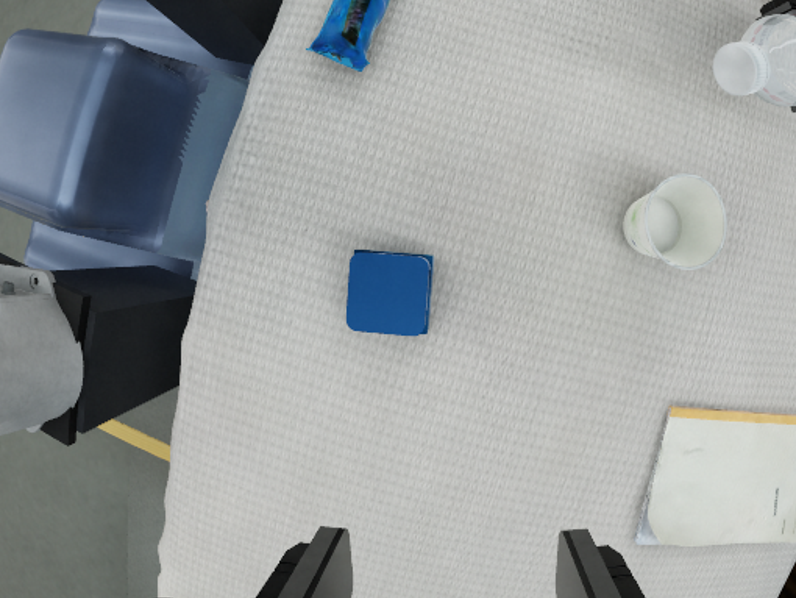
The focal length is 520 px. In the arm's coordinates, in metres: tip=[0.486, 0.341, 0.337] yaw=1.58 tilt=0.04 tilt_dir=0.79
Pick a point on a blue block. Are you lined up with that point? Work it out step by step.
Blue block: pixel (400, 303)
Spot straight below the gripper: (452, 344)
Error right in the picture ≈ -0.039 m
Error up in the picture ≈ 0.040 m
Picture right, in the arm's axes = (cos(yaw), sin(yaw)) = (cos(1.58), sin(1.58)) = (-0.009, 1.000)
Picture up, in the arm's axes = (-sin(yaw), cos(yaw)) = (-1.000, -0.009)
Move = error right × picture right + error up × picture up = -0.039 × (-0.009, 1.000) + 0.040 × (-1.000, -0.009) = (-0.040, -0.039) m
Target = tip + move = (0.486, 0.341) + (-0.040, -0.039) = (0.446, 0.302) m
Distance to move = √((-0.040)² + (-0.039)²) = 0.056 m
Lined up (within 0.02 m)? 0.056 ≥ 0.02, so no
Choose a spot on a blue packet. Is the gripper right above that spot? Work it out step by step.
Blue packet: pixel (355, 10)
Spot straight below the gripper: (452, 344)
Error right in the picture ≈ -0.084 m
Error up in the picture ≈ 0.286 m
Picture right, in the arm's axes = (cos(yaw), sin(yaw)) = (cos(1.58), sin(1.58)) = (-0.009, 1.000)
Picture up, in the arm's axes = (-sin(yaw), cos(yaw)) = (-1.000, -0.009)
Move = error right × picture right + error up × picture up = -0.084 × (-0.009, 1.000) + 0.286 × (-1.000, -0.009) = (-0.285, -0.087) m
Target = tip + move = (0.486, 0.341) + (-0.285, -0.087) = (0.201, 0.254) m
Distance to move = √((-0.285)² + (-0.087)²) = 0.298 m
Lined up (within 0.02 m)? 0.298 ≥ 0.02, so no
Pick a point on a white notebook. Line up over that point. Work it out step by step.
White notebook: pixel (687, 497)
Spot straight below the gripper: (452, 344)
Error right in the picture ≈ 0.226 m
Error up in the picture ≈ -0.157 m
Picture right, in the arm's axes = (cos(yaw), sin(yaw)) = (cos(1.58), sin(1.58)) = (-0.009, 1.000)
Picture up, in the arm's axes = (-sin(yaw), cos(yaw)) = (-1.000, -0.009)
Move = error right × picture right + error up × picture up = 0.226 × (-0.009, 1.000) + (-0.157) × (-1.000, -0.009) = (0.155, 0.227) m
Target = tip + move = (0.486, 0.341) + (0.155, 0.227) = (0.641, 0.568) m
Distance to move = √(0.155² + 0.227²) = 0.275 m
Lined up to begin with (within 0.02 m)? 0.275 ≥ 0.02, so no
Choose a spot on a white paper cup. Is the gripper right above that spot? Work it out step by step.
White paper cup: pixel (671, 219)
Spot straight below the gripper: (452, 344)
Error right in the picture ≈ 0.194 m
Error up in the picture ≈ 0.108 m
Picture right, in the arm's axes = (cos(yaw), sin(yaw)) = (cos(1.58), sin(1.58)) = (-0.009, 1.000)
Picture up, in the arm's axes = (-sin(yaw), cos(yaw)) = (-1.000, -0.009)
Move = error right × picture right + error up × picture up = 0.194 × (-0.009, 1.000) + 0.108 × (-1.000, -0.009) = (-0.110, 0.193) m
Target = tip + move = (0.486, 0.341) + (-0.110, 0.193) = (0.376, 0.534) m
Distance to move = √((-0.110)² + 0.193²) = 0.222 m
Lined up (within 0.02 m)? 0.222 ≥ 0.02, so no
